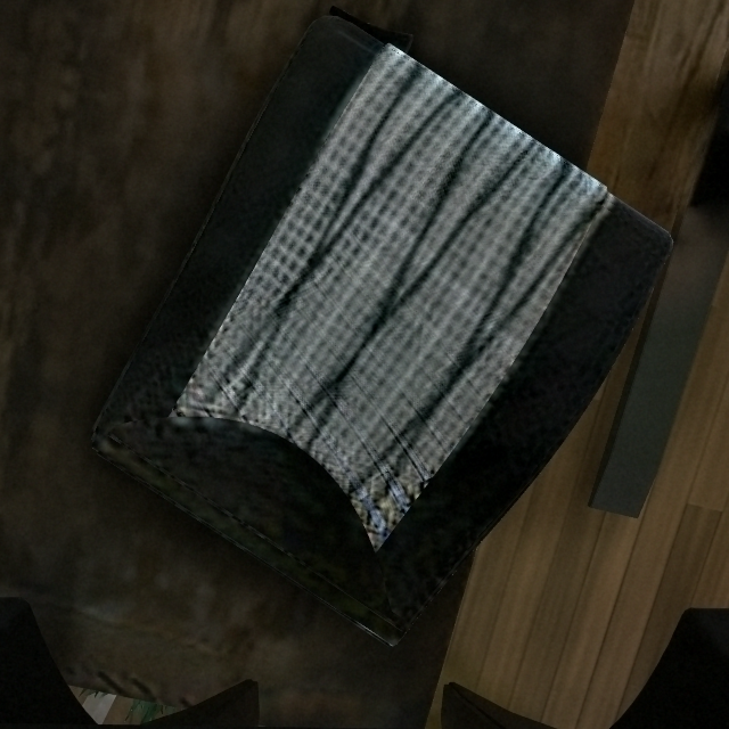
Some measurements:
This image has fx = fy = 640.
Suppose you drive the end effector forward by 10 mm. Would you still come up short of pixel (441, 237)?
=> yep
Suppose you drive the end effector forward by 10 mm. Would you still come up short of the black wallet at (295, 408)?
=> yep
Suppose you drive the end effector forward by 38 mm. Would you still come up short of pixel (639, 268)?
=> nope
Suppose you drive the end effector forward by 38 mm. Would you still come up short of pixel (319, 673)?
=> nope
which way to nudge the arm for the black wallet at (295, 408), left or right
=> left
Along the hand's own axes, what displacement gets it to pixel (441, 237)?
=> 0.7 in right; 4.0 in up; 1.0 in forward
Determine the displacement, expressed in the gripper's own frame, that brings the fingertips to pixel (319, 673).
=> 0.4 in left; 0.7 in down; 0.9 in forward
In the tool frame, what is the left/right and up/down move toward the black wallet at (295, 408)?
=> 0.5 in left; 2.6 in up
